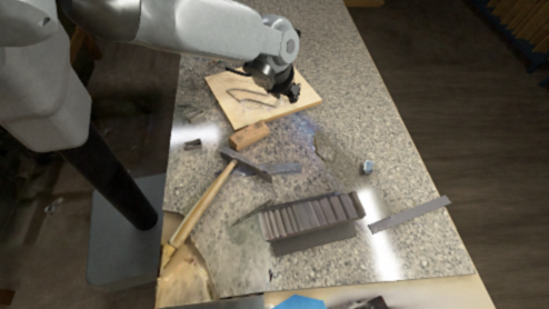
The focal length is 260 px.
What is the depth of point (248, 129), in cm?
79.3
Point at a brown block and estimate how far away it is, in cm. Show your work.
Pixel: (255, 129)
Edge pixels: (231, 144), (266, 126)
Span in the image = √((266 − 231)² + (144 − 126)²) = 39 px
Actual span ≈ 12.4 cm
Depth = focal length × actual span / span in the image = 260 × 12.4 / 39 = 82.7 cm
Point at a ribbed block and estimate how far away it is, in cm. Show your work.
Pixel: (319, 215)
Edge pixels: (263, 234), (363, 208)
Span in the image = √((363 − 263)² + (234 − 208)²) = 103 px
Actual span ≈ 24.7 cm
Depth = focal length × actual span / span in the image = 260 × 24.7 / 103 = 62.3 cm
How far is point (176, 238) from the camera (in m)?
0.617
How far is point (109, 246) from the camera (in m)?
1.319
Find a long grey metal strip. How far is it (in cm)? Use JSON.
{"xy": [372, 227], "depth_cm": 67.5}
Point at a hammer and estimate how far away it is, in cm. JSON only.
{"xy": [185, 225], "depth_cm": 63.2}
